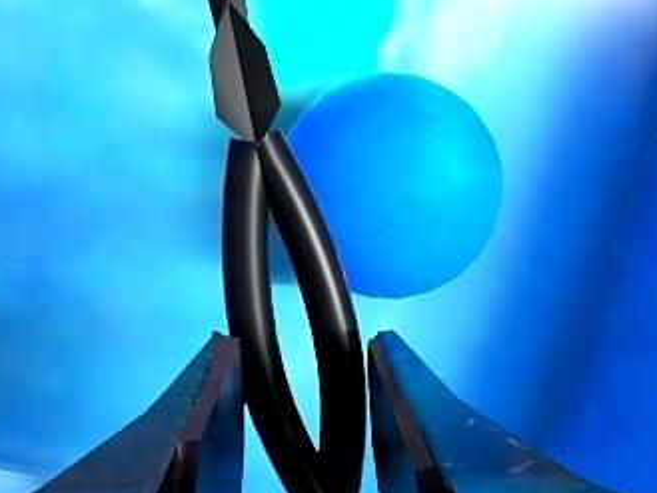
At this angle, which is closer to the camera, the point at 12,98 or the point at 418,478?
the point at 418,478

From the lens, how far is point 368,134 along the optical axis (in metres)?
0.186

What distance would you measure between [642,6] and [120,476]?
0.203 metres

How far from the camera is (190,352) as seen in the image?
24.8 centimetres

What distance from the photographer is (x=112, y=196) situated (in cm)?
23.4

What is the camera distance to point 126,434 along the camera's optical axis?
10.0 centimetres

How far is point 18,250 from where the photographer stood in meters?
0.235

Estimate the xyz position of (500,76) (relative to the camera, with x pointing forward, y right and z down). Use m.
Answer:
(0.235, 0.048, -0.047)

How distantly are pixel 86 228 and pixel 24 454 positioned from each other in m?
0.073

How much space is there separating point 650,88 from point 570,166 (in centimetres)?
3.1

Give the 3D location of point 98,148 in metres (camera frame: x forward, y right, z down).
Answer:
(0.230, -0.063, -0.027)

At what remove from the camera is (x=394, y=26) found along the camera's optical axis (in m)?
0.229

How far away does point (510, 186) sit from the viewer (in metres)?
0.244

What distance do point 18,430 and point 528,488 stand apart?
0.670 ft

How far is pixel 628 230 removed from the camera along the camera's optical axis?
0.247 metres

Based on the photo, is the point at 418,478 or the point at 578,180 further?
the point at 578,180

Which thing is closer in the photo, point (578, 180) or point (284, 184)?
point (284, 184)

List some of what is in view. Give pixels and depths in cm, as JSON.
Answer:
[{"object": "black snips", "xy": [248, 208], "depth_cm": 14.2}]
